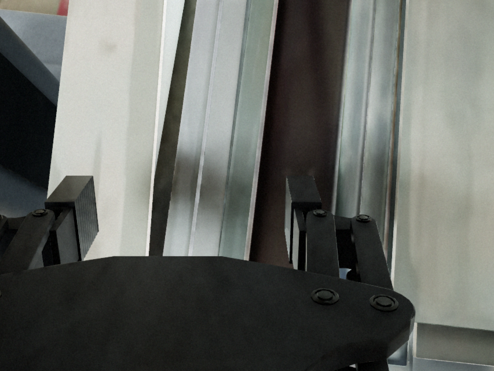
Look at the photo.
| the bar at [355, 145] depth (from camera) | 8.8 inches. |
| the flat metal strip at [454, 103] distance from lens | 8.3 inches. |
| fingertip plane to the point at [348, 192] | 2.0 inches. |
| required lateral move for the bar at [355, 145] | Right. |
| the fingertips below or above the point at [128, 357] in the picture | Above. |
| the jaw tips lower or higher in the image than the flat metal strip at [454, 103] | Lower. |
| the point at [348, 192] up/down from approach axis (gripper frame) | 0.7 inches down. |
